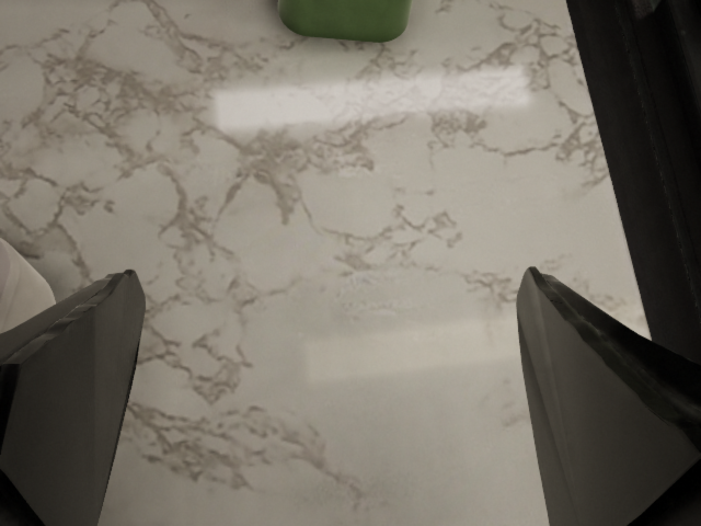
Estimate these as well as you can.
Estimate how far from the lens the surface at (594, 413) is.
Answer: Roughly 10.6 cm.
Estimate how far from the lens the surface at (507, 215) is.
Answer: Roughly 24.3 cm.
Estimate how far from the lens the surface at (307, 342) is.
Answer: Roughly 22.5 cm.
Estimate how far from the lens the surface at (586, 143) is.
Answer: Roughly 25.4 cm.
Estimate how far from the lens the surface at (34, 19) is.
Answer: Roughly 25.2 cm.
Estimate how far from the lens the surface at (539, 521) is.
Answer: Roughly 21.4 cm.
